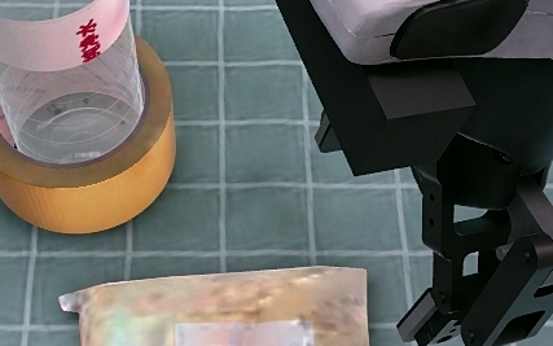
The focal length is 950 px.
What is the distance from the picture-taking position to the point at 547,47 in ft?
0.768

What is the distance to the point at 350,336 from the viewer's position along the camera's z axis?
429 millimetres

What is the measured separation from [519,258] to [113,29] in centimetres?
18.7

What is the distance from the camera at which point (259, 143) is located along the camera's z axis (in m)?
0.505

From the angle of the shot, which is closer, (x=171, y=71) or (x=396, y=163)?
(x=396, y=163)

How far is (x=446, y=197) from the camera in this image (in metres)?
0.318

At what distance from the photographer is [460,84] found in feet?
0.763

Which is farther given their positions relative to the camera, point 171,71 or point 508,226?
point 171,71

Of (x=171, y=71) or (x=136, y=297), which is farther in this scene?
(x=171, y=71)

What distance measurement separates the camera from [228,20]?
0.543 metres

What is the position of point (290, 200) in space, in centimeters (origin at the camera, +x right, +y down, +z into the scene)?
(0.7, 1.4, 49.0)

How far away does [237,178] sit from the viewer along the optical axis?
495 millimetres

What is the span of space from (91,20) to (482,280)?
176 mm

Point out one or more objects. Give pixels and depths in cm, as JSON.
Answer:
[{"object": "yellowish tape roll", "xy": [135, 178], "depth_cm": 44.8}]

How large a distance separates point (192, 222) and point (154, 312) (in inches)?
2.53

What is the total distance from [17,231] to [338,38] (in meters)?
0.299

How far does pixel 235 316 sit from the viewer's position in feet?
1.401

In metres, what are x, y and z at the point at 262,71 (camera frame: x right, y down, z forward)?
(-0.008, -0.056, 0.527)
